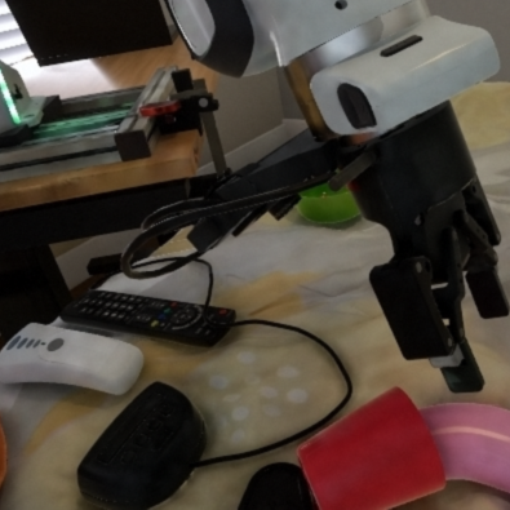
- the white remote control at 66,351 longest dimension: 13.8cm.
- measured depth of the red cup at 385,431: 37.2cm.
- the red cup at 385,431 / the white remote control at 66,351 distance: 30.9cm.
- the white remote control at 66,351 real width: 4.8cm.
